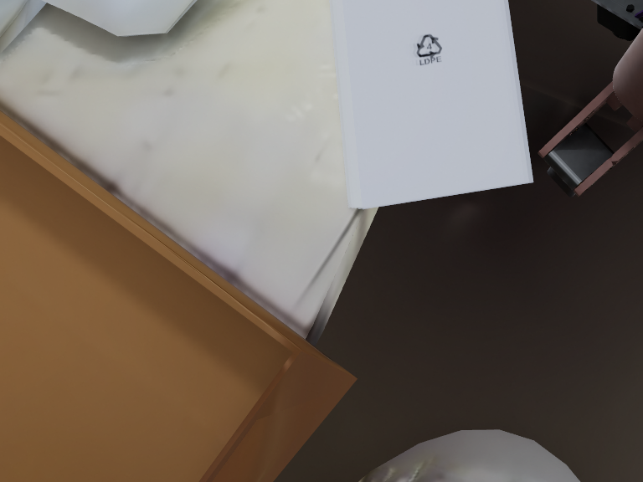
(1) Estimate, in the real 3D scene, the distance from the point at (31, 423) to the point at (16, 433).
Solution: 13 millimetres
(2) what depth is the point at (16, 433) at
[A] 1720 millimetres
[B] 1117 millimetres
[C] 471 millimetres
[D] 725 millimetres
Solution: [D] 725 millimetres
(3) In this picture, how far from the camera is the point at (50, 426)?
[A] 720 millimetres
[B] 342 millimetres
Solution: [A] 720 millimetres
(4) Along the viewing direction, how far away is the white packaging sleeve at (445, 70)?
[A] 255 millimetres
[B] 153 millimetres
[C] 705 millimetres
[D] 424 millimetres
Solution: [C] 705 millimetres
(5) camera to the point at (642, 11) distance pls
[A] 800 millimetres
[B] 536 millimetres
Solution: [B] 536 millimetres
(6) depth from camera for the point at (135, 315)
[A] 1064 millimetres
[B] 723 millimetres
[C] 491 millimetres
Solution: [B] 723 millimetres
